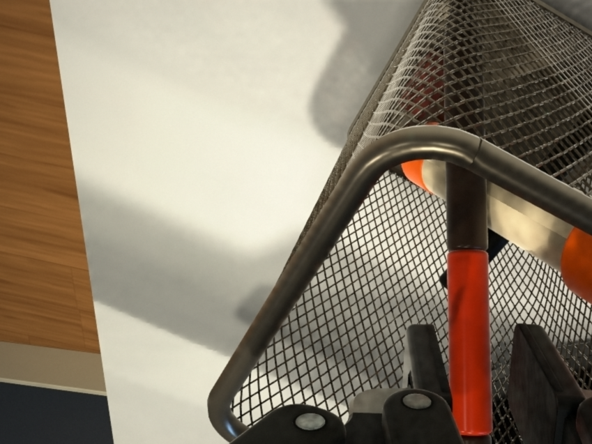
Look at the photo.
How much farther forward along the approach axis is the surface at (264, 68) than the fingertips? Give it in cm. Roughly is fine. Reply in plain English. Approximately 7 cm.
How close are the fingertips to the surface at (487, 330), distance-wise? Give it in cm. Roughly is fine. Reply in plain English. I estimate 1 cm.
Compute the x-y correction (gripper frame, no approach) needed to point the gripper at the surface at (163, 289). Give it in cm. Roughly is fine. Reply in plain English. Go 11 cm to the left and 3 cm down.
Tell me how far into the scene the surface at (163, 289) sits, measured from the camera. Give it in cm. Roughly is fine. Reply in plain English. The surface at (163, 289) sits about 29 cm away.
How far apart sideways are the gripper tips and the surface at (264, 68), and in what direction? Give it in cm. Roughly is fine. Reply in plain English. 6 cm to the left, more or less.
